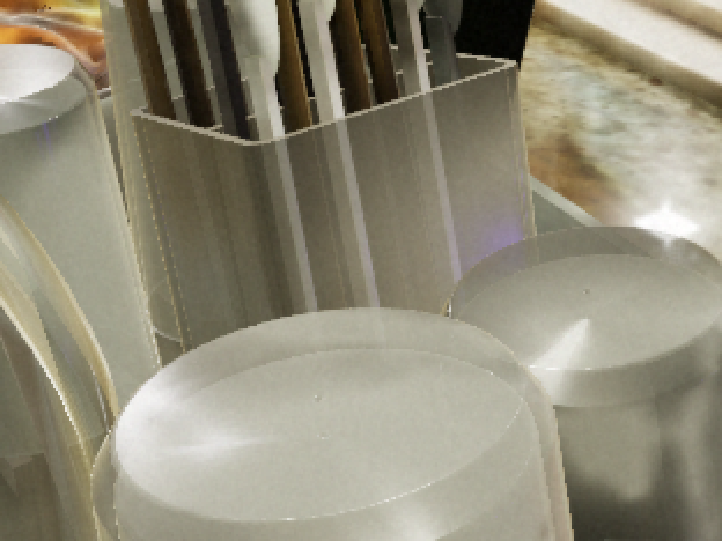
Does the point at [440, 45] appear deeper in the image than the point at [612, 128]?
No.
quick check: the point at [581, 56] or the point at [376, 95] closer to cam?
point at [376, 95]
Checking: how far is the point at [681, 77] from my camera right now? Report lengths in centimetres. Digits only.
62.5
